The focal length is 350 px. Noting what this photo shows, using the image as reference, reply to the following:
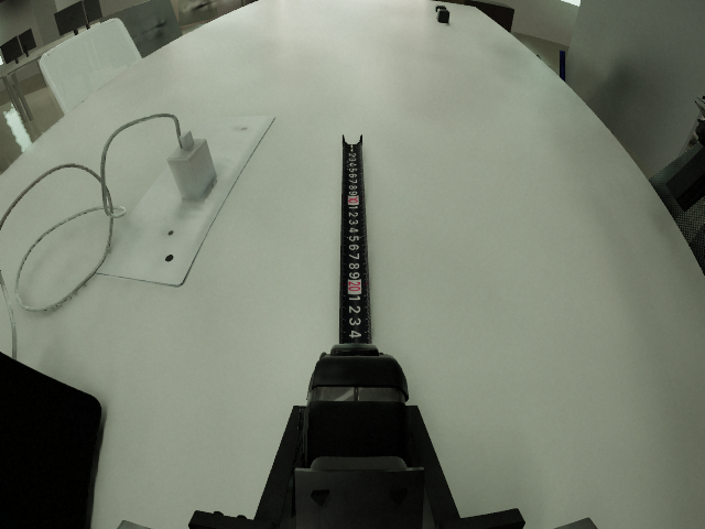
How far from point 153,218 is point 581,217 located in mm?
460

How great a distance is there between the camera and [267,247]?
0.964 feet

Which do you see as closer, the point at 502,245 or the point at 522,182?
the point at 502,245

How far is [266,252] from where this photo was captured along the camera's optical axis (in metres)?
0.290

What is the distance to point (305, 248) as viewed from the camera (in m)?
0.293

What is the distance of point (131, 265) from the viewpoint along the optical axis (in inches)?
11.01

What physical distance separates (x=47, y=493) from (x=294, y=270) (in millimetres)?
256

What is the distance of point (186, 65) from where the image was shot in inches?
26.69

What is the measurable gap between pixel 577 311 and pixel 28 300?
0.533m

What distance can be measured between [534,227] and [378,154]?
19.1 centimetres

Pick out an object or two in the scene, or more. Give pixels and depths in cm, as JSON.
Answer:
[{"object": "white charger plug", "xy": [192, 162], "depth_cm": 30.5}, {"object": "charging cable", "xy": [184, 139], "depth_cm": 29.3}, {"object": "black tape measure", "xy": [345, 417], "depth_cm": 12.2}]

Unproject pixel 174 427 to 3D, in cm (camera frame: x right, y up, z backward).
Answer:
(-11.9, -10.8, -19.3)

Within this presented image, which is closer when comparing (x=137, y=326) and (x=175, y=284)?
(x=137, y=326)

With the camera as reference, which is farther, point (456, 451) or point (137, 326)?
point (137, 326)

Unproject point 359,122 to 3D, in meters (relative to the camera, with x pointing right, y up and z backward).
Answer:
(0.010, 0.189, -0.437)

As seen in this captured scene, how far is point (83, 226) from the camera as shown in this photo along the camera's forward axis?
31.8 centimetres

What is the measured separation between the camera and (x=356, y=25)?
0.867 meters

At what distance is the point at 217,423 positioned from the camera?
0.197m
